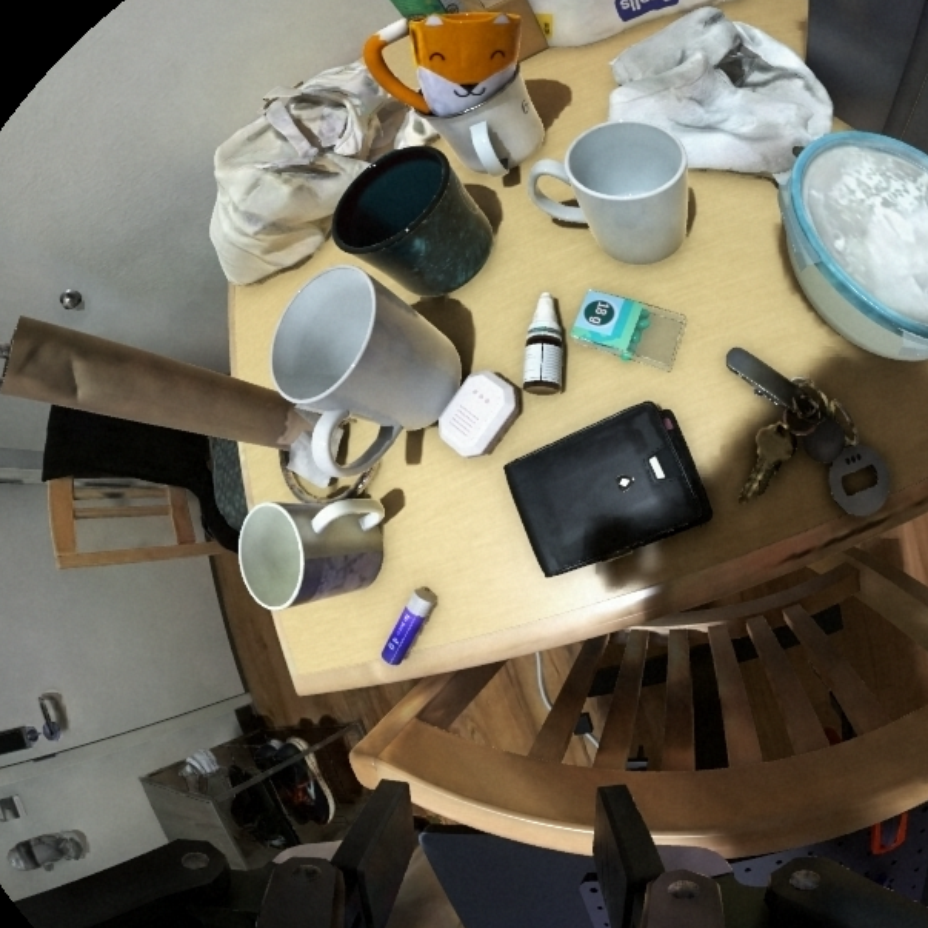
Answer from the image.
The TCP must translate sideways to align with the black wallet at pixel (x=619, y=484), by 6 centimetres right.
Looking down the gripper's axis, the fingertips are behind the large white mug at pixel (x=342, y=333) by 17 centimetres.
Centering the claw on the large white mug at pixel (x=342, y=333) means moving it 13 centimetres left and 23 centimetres up.
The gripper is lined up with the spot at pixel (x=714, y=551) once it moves 13 centimetres right and 7 centimetres up.
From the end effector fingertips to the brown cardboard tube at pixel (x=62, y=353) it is 29 centimetres.
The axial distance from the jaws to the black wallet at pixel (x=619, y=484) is 16 centimetres.
